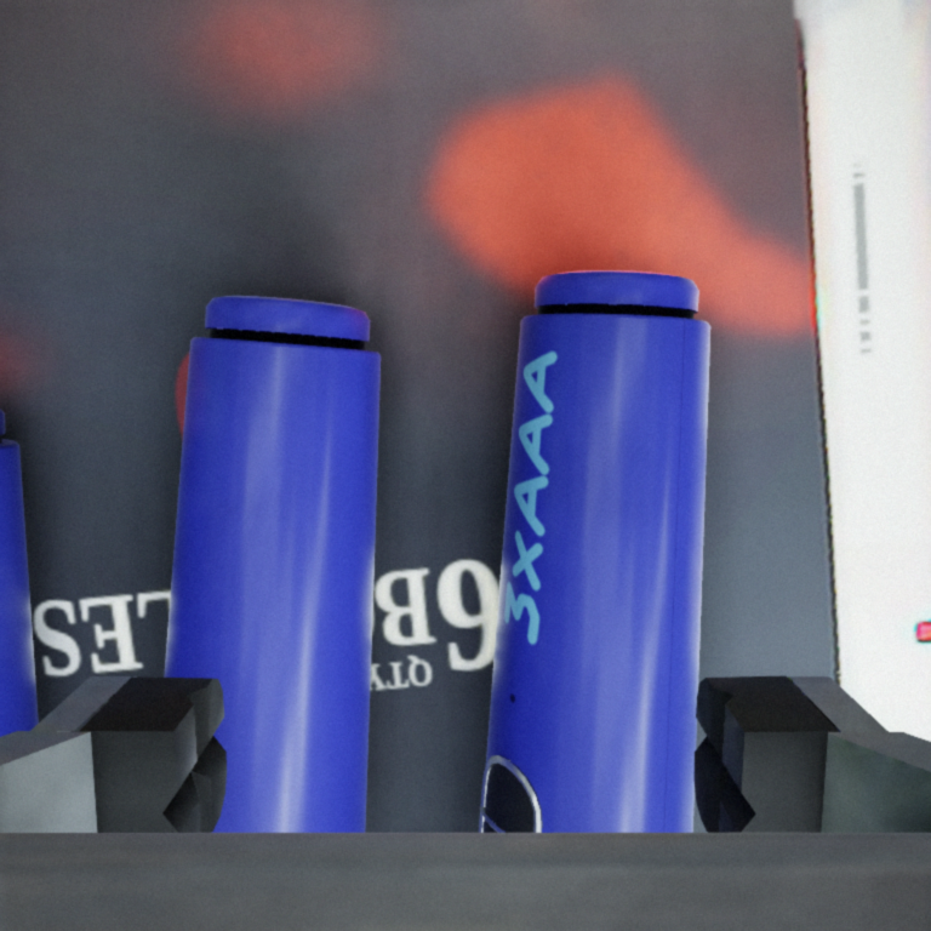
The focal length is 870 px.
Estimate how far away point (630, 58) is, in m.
0.161
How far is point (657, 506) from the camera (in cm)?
13.7
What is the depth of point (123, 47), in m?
0.160
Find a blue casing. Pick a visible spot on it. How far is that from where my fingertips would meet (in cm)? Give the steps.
Where the fingertips would meet: pixel (460, 729), depth ≈ 10.6 cm
Blue casing: pixel (621, 363), depth ≈ 13.4 cm
Ahead = object depth − fingertip depth = 13.4 − 10.6 = 2.8 cm
Right of the fingertips ≈ 2.5 cm
Down from the fingertips ≈ -4.8 cm
Straight-line distance = √(ahead² + right² + down²) = √(2.8² + 2.5² + (-4.8)²) = 6.1 cm
